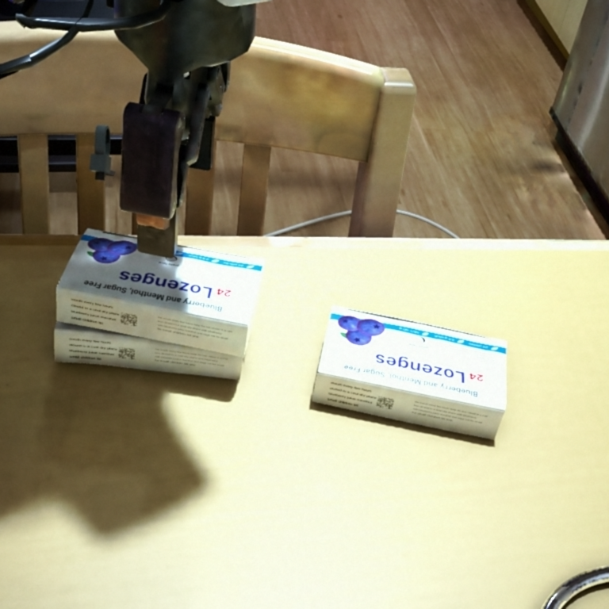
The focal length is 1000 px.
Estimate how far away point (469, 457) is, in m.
0.636
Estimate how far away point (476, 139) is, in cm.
246.2
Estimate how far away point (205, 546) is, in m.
0.560
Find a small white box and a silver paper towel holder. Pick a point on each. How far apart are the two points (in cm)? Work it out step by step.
Small white box: at (182, 308), depth ≈ 61.8 cm
Silver paper towel holder: at (584, 580), depth ≈ 56.6 cm
Gap in the image plane ≈ 27.9 cm
Depth gap = 61.8 - 56.6 = 5.2 cm
Straight-line distance = sqrt(gap in the image plane^2 + depth gap^2) = sqrt(27.9^2 + 5.2^2) = 28.4 cm
